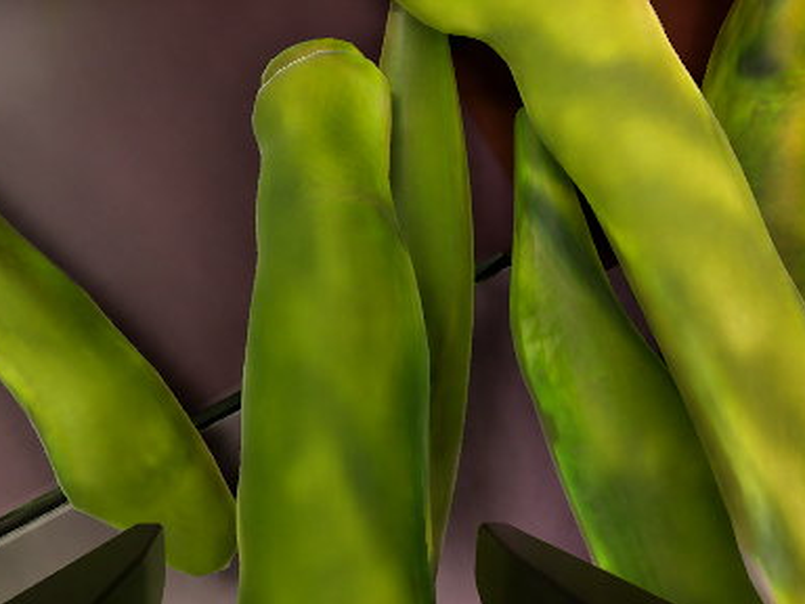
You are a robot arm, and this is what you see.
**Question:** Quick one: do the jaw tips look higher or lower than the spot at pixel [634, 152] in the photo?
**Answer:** Lower.

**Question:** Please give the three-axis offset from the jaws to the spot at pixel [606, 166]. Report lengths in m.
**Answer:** Right: 0.055 m, up: 0.061 m, forward: 0.031 m.

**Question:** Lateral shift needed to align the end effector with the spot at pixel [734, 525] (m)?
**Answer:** Right: 0.075 m.

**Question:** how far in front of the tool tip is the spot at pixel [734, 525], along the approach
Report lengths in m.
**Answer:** 0.011 m.

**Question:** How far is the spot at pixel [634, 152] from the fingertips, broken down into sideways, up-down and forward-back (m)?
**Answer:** Right: 0.059 m, up: 0.064 m, forward: 0.028 m.

